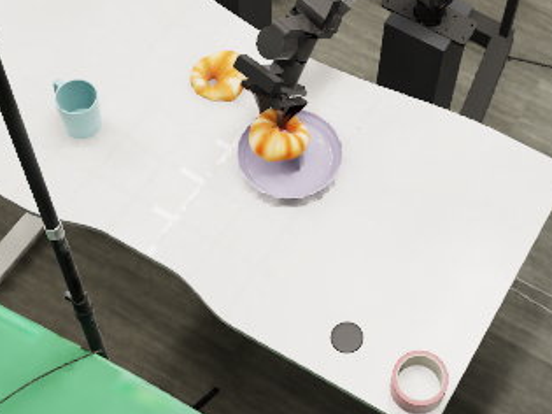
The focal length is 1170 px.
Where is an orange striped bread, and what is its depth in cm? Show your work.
Position in the image: (283, 144)
Edge pixels: (248, 135), (310, 135)
Apparent size = 310 − 248 = 62 px
Physical size ≈ 11.1 cm
Depth = focal length × physical size / apparent size = 1170 × 11.1 / 62 = 209.5 cm
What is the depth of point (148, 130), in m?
2.21
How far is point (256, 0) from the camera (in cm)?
274.2
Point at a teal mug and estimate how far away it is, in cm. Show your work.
Position in the image: (83, 125)
Edge pixels: (74, 79), (82, 139)
Apparent size = √((82 − 74)² + (139 − 79)²) = 61 px
Physical size ≈ 11.5 cm
Depth = focal length × physical size / apparent size = 1170 × 11.5 / 61 = 220.6 cm
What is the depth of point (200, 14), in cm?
238.2
